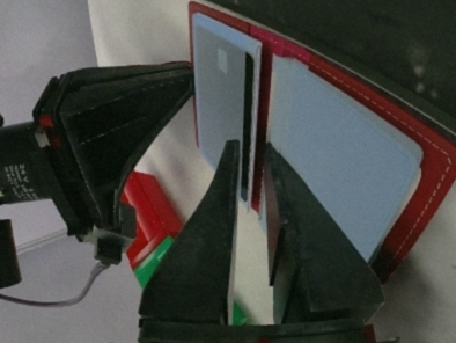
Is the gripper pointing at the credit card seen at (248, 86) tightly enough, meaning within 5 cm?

Yep

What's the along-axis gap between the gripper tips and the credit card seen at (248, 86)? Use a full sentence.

The forward distance from the fingertips along the approach axis to the credit card seen at (248, 86) is 1.1 cm.

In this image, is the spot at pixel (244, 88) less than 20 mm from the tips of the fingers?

Nope

